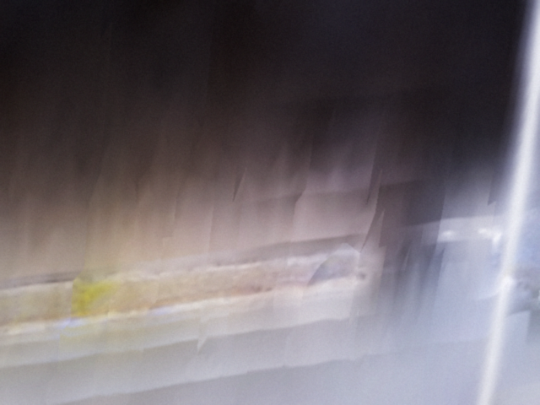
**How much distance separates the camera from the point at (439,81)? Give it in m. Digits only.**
1.87

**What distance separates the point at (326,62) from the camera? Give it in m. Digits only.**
1.82

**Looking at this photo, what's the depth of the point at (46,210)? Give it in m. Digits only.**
1.81

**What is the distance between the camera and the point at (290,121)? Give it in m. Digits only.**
1.84

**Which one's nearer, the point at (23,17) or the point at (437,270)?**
point at (23,17)

